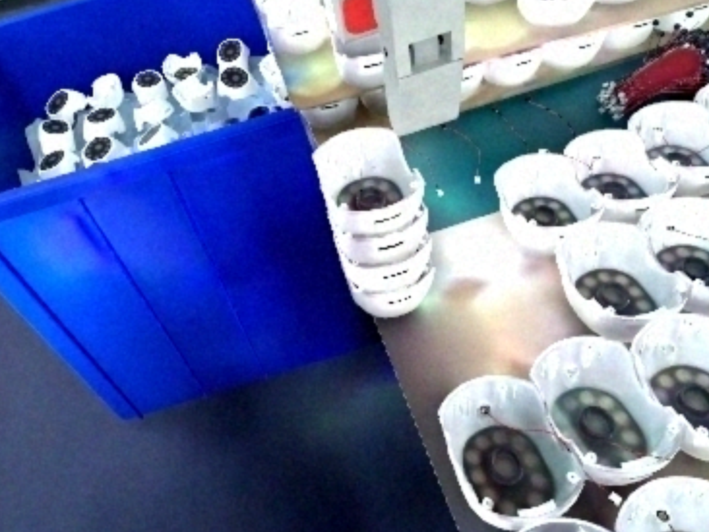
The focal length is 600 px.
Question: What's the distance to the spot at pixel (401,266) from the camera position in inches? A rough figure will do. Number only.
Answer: 16

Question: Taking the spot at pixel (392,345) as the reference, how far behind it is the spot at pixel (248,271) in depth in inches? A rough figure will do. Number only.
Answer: 23

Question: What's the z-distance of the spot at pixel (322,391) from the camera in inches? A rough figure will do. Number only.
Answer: 51

